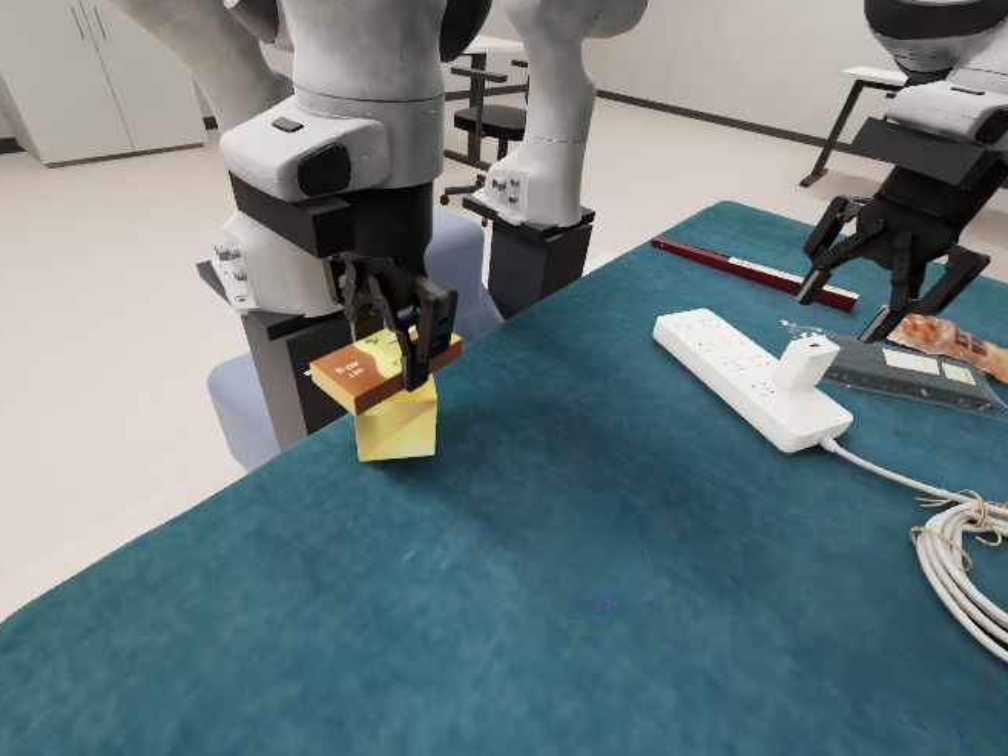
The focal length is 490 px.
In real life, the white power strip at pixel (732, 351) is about 247 millimetres long.
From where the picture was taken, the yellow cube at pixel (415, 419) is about 428 millimetres away.
